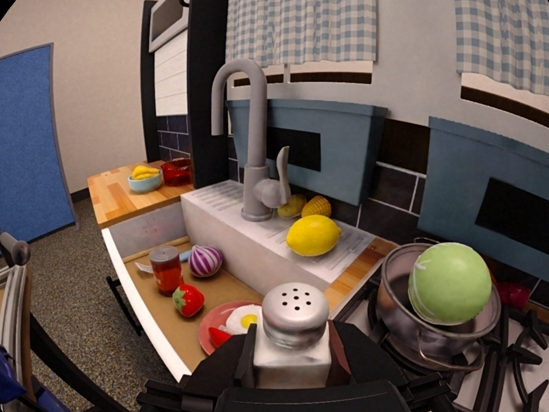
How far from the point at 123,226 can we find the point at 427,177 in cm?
43.7

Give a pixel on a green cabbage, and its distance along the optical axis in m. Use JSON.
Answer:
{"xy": [450, 300], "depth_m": 0.096}

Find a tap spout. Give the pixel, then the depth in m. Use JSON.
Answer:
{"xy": [243, 64], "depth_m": 0.267}

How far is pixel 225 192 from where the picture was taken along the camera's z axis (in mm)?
424

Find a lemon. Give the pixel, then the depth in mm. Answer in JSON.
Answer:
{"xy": [309, 229], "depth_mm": 231}

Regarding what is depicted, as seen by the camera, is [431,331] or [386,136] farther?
[386,136]

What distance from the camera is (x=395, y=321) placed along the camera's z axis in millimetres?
114

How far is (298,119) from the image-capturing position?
26.9cm

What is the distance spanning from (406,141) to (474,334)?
339 millimetres

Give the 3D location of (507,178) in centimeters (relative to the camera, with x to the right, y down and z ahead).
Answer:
(19.7, -2.6, 12.8)

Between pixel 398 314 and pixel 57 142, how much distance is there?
1.869 meters

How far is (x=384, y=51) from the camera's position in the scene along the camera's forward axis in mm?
206

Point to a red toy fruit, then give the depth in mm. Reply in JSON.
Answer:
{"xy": [183, 297], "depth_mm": 255}

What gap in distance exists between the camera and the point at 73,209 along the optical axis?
1.278 m

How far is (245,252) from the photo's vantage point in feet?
1.012

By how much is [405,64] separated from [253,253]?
291 millimetres

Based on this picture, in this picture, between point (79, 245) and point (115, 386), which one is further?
point (79, 245)

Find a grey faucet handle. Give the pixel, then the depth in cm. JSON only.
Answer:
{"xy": [274, 190], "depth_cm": 29.1}

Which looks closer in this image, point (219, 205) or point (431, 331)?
point (431, 331)

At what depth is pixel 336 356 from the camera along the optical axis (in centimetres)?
6.3

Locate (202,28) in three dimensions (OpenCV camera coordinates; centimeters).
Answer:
(-13.0, -31.9, 32.5)

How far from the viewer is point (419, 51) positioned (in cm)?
17.9
